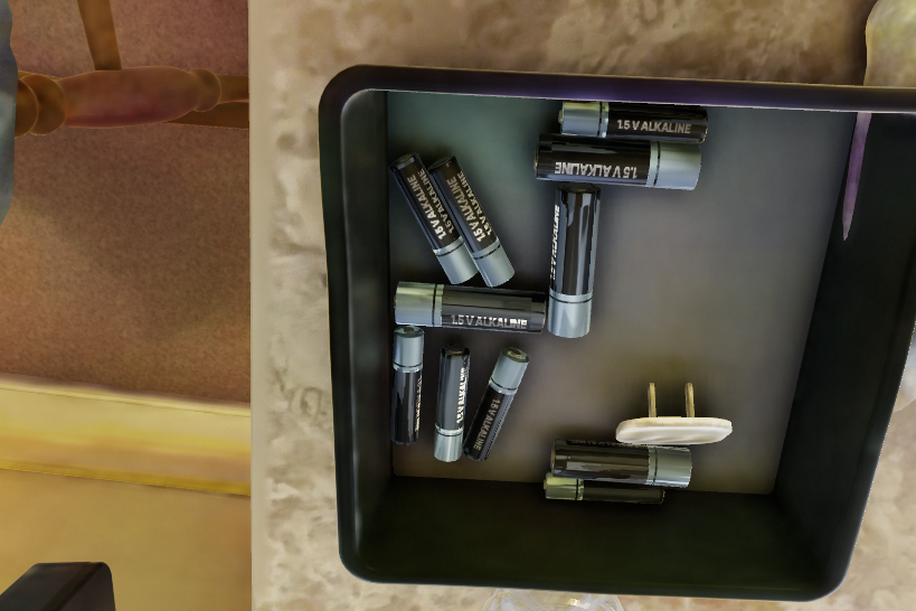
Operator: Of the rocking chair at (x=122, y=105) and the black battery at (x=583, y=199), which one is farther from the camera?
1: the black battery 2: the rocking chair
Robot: 2: the rocking chair
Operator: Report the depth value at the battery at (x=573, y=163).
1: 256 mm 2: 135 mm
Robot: 1: 256 mm
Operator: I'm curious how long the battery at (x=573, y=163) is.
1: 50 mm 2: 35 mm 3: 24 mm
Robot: 1: 50 mm
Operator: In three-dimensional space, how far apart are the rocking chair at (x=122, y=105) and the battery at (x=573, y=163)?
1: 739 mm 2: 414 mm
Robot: 2: 414 mm
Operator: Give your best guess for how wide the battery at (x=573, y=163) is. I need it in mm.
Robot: 14 mm
